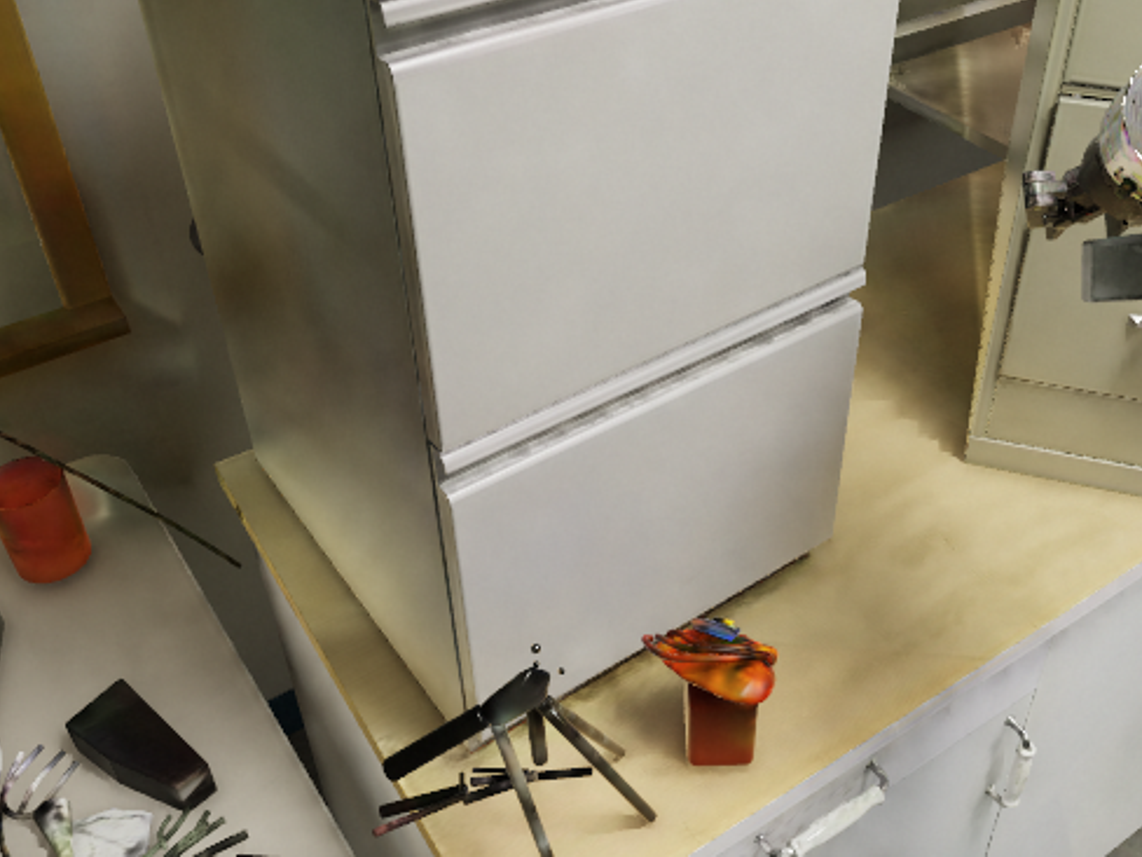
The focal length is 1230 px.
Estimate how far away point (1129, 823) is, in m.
1.793
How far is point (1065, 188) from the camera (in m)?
0.870
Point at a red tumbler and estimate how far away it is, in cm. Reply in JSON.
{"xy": [45, 499], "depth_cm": 133.0}
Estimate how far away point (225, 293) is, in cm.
113.4
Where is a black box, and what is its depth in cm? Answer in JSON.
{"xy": [160, 769], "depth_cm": 115.5}
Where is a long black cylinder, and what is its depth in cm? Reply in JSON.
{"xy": [415, 755], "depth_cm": 81.3}
